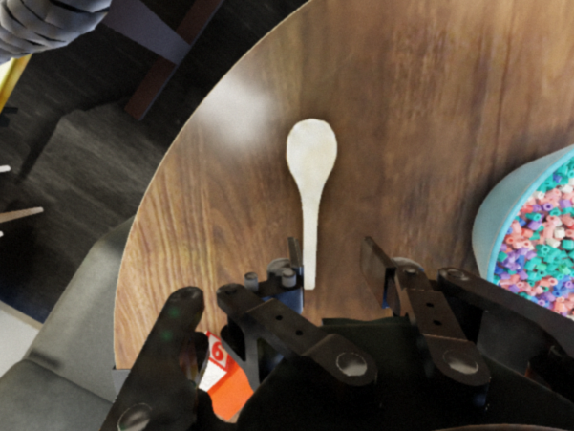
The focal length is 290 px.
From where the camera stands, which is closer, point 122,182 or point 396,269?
point 396,269

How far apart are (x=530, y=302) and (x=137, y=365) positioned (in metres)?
0.130

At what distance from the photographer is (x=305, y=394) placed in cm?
7.5

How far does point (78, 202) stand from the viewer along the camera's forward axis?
3.817 ft

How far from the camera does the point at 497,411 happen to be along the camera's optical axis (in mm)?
72

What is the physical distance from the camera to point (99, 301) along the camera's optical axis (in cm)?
84.7

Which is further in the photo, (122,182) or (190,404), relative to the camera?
(122,182)

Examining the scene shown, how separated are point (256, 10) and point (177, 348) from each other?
1192 mm

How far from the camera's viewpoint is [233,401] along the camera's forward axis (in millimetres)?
260

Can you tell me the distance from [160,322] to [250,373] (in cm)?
3.7

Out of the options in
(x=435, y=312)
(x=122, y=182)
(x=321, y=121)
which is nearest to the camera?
(x=435, y=312)

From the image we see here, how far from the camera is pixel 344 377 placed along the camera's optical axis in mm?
70

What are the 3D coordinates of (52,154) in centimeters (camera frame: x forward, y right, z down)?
(109.5, -95.9, -25.0)

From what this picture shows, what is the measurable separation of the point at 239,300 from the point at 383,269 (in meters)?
0.070

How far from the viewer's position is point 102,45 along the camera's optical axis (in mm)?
988

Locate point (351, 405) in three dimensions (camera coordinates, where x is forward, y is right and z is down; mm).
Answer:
(70, 15, 44)

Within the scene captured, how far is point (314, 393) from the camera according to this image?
0.075m

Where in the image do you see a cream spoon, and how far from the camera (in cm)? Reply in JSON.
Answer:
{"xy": [305, 168], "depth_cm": 22.1}
